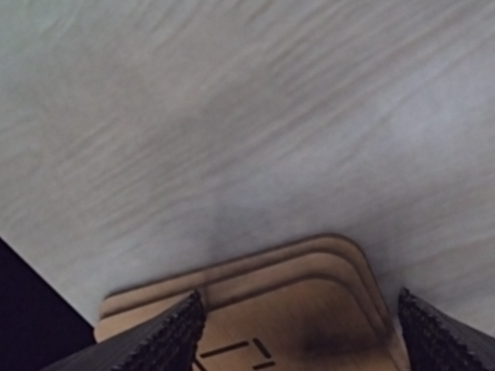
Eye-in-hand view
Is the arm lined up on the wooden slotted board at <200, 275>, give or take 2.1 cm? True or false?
false
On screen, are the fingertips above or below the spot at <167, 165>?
below
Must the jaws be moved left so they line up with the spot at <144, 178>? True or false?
true
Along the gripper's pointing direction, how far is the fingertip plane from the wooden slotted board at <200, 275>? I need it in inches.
about 0.3 in
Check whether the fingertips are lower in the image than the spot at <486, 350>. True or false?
false
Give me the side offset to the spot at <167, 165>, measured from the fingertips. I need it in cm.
left by 5.5 cm
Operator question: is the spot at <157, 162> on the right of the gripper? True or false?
false
